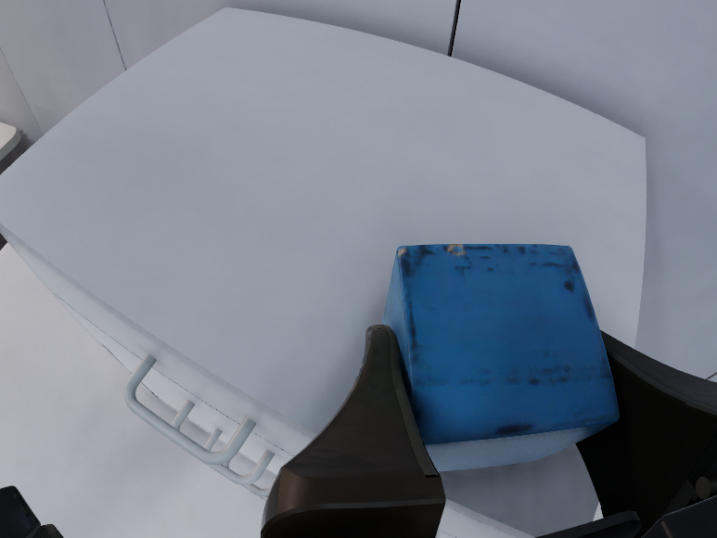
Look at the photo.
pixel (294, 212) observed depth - 7.7 in
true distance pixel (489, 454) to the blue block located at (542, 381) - 1.1 in
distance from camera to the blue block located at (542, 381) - 3.6 in
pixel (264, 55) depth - 11.0 in
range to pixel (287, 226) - 7.5 in
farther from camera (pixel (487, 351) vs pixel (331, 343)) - pixel (331, 343)
